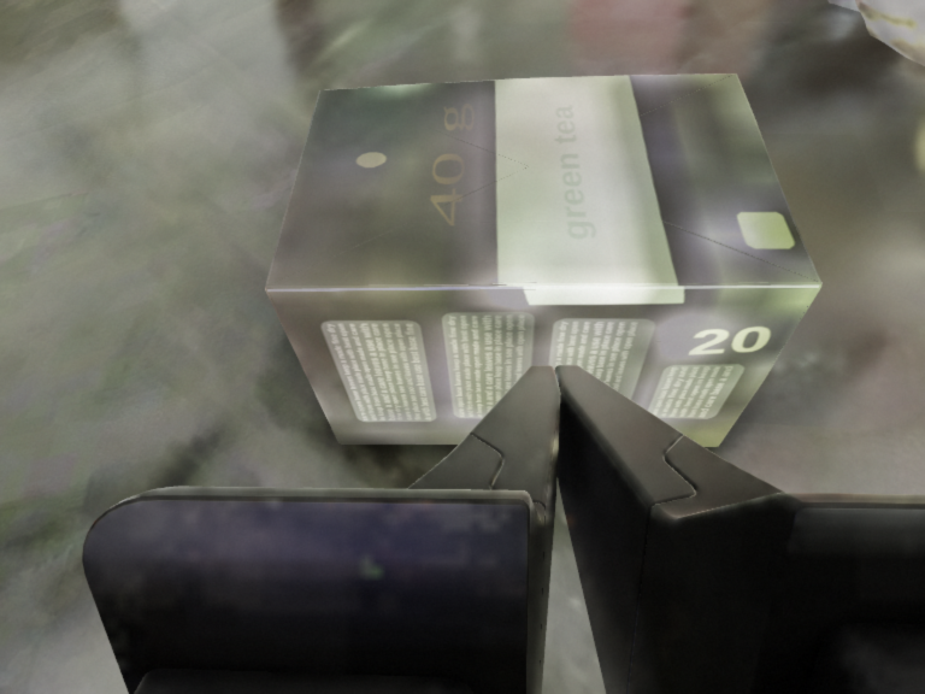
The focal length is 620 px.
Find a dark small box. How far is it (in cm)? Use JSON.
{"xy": [440, 199], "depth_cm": 16.0}
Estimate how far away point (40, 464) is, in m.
0.219
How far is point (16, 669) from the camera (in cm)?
18.0
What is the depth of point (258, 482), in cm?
21.1
